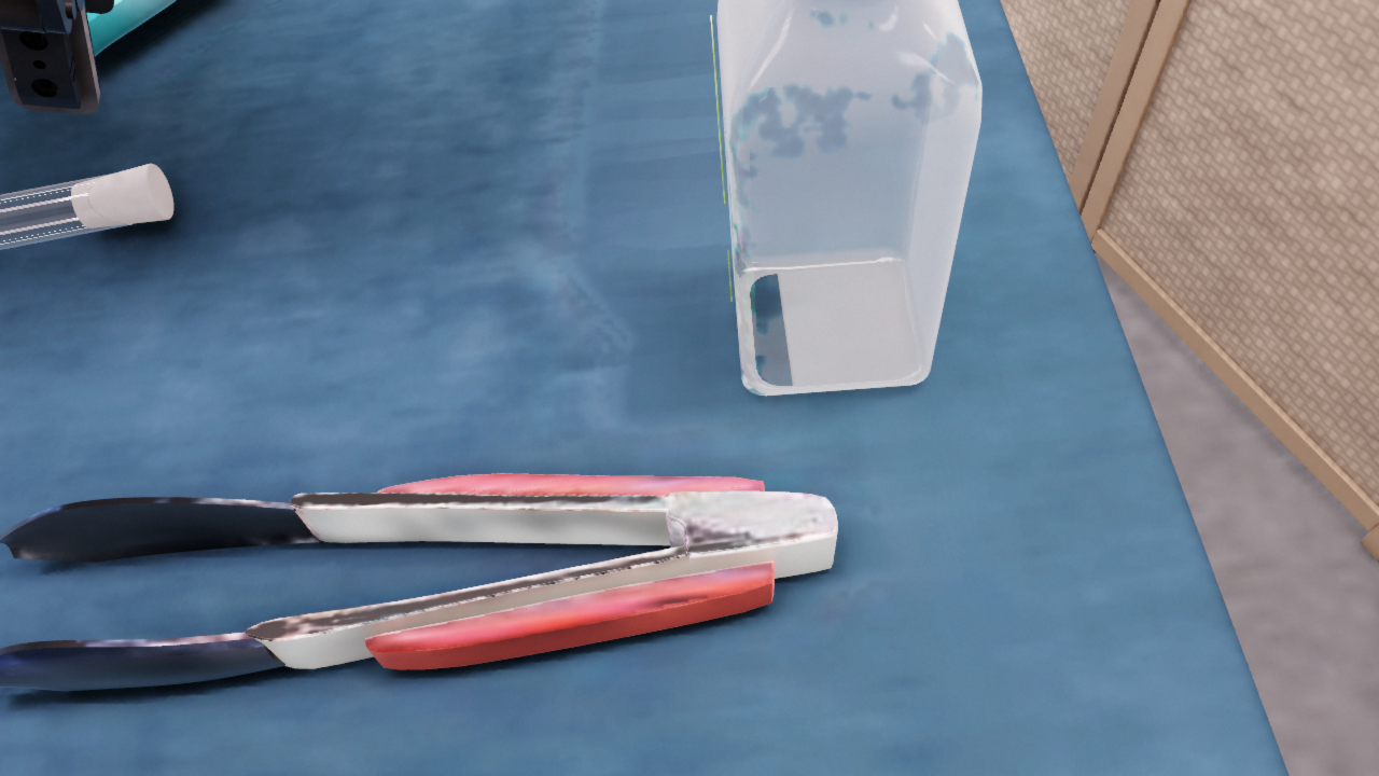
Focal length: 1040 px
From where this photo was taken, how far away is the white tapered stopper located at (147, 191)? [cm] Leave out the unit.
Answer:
36
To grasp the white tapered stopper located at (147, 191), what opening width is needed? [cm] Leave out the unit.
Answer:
2
